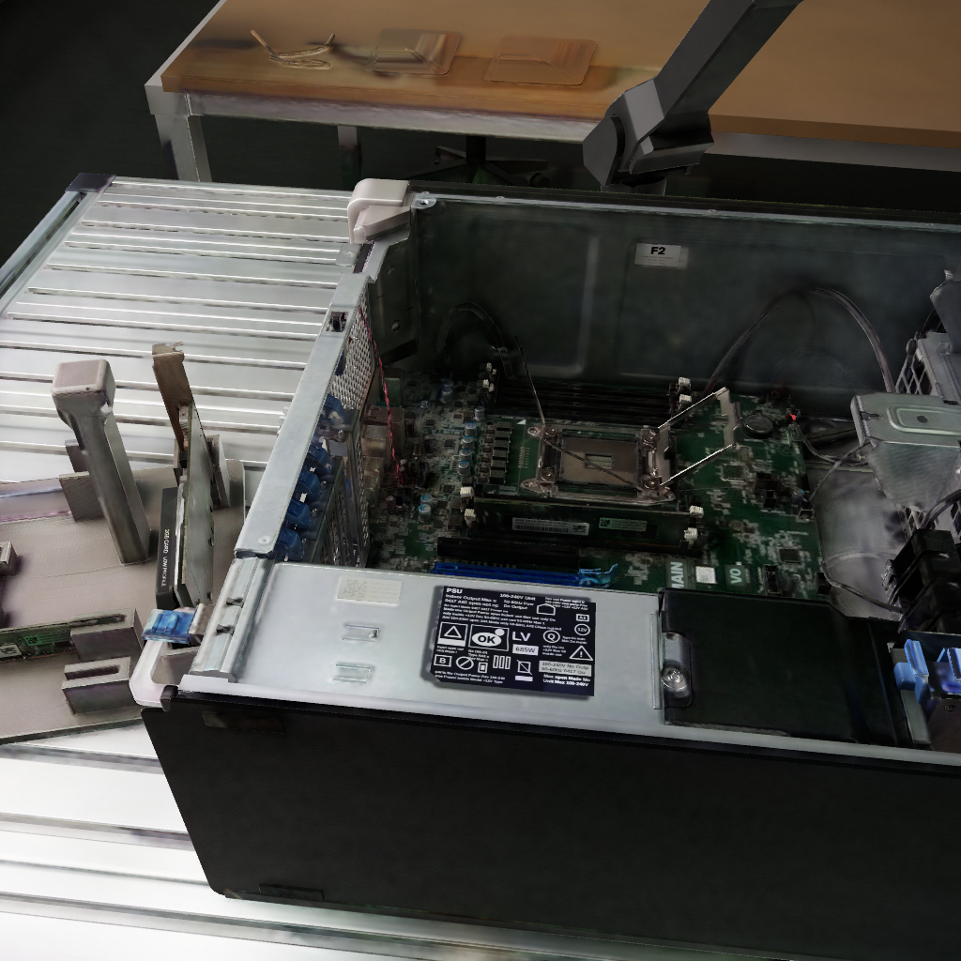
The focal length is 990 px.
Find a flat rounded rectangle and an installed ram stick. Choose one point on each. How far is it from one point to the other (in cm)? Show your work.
Flat rounded rectangle: at (413, 53), depth ≈ 148.2 cm
Installed ram stick: at (556, 519), depth ≈ 61.4 cm
Offset across the image ≈ 68.2 cm
Depth offset = 148.2 - 61.4 = 86.8 cm
Straight-line distance = √(offset across the image² + depth offset²) = √(68.2² + 86.8²) = 110.4 cm
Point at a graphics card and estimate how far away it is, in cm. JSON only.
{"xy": [192, 508], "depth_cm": 57.2}
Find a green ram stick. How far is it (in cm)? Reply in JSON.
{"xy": [60, 641], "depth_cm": 56.9}
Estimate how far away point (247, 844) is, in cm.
44.1
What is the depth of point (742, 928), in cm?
44.7
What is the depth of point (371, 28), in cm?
156.4
